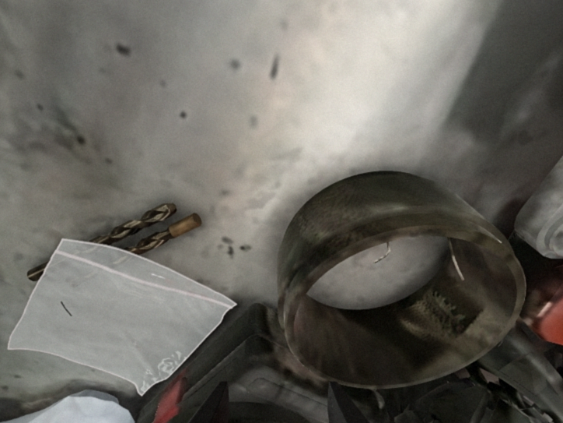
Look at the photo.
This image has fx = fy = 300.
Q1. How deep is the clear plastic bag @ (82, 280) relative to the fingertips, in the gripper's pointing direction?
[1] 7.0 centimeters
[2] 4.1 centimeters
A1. [1]

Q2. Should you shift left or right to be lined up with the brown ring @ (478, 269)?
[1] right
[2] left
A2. [1]

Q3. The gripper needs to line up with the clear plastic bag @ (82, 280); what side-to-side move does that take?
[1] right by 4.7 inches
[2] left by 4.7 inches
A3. [2]

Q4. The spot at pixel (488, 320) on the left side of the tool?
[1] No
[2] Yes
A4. [1]

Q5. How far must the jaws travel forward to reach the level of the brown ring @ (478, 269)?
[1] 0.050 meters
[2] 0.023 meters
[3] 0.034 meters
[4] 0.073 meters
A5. [1]

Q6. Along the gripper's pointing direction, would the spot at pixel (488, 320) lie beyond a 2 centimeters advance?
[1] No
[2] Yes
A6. [2]

